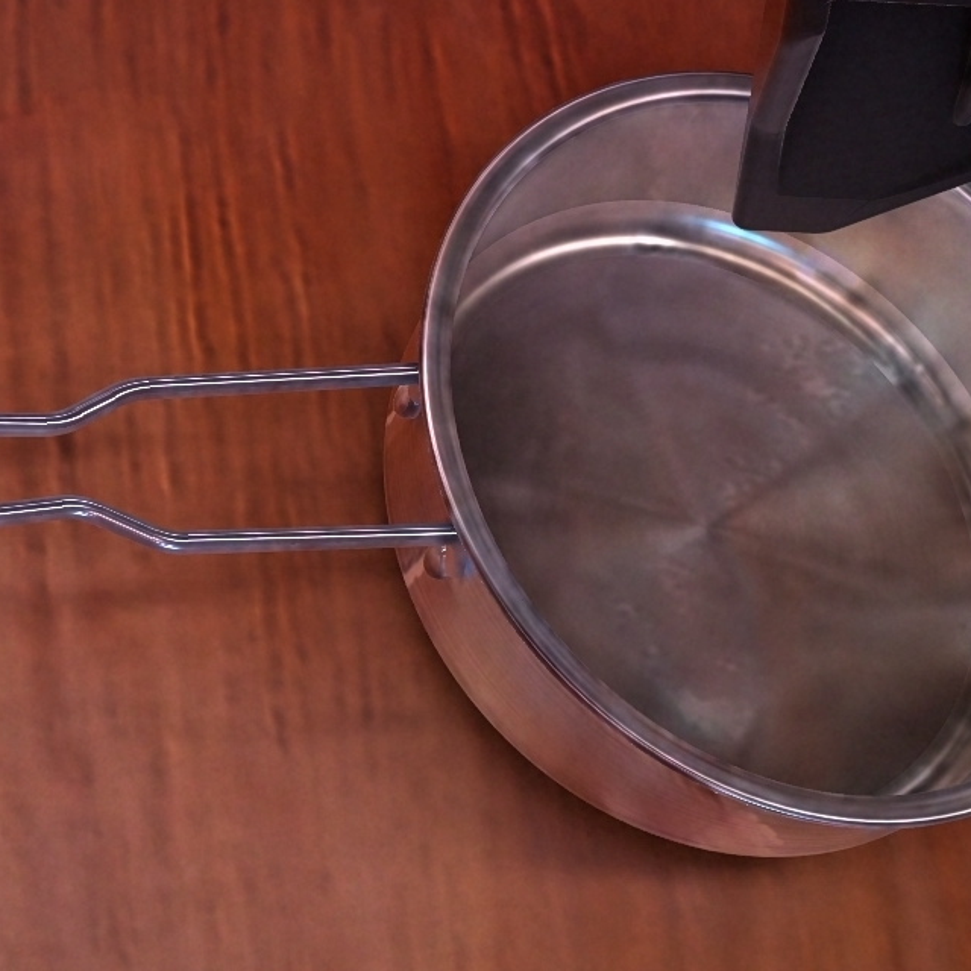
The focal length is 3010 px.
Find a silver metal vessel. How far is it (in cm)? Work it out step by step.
Position in the image: (706, 651)
Opposite edges: (449, 670), (688, 71)
Size in the image = sqrt((688 - 449)**2 + (670 - 71)**2) = 645 px
Actual size ~ 8.0 cm
Depth = focal length * actual size / size in the image = 3010 * 8.0 / 645 = 37.3 cm
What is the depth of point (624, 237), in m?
0.39
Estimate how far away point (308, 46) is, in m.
0.39
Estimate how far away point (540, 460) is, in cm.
37.1
